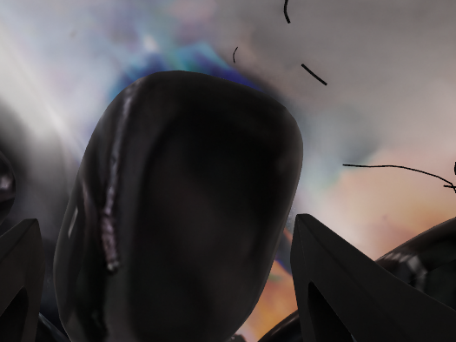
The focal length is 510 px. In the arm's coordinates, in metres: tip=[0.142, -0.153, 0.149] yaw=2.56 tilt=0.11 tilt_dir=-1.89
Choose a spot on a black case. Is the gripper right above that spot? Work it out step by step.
Black case: at (206, 232)
Spot straight below the gripper: (173, 133)
Offset right in the image ≈ 0.011 m
Offset up in the image ≈ -0.037 m
Image right, in the arm's axes = (cos(yaw), sin(yaw)) = (cos(2.56), sin(2.56)) = (-0.836, 0.549)
Image up, in the arm's axes = (-sin(yaw), cos(yaw)) = (-0.549, -0.836)
Move = offset right × image right + offset up × image up = 0.011 × (-0.836, 0.549) + (-0.037) × (-0.549, -0.836) = (0.011, 0.037) m
Target = tip + move = (0.142, -0.153) + (0.011, 0.037) = (0.153, -0.116) m
Distance to move = √(0.011² + 0.037²) = 0.039 m
Lined up (within 0.02 m)? 0.039 ≥ 0.02, so no
